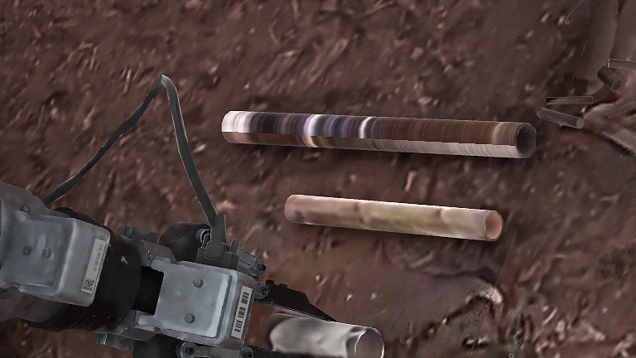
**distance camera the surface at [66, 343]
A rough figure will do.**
Roughly 1.7 m.

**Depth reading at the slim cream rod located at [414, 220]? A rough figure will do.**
Roughly 1.5 m.

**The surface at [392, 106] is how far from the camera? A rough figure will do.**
Roughly 1.6 m.

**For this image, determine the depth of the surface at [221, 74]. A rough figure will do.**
Roughly 1.7 m.

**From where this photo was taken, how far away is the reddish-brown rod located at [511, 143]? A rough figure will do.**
Roughly 1.5 m.

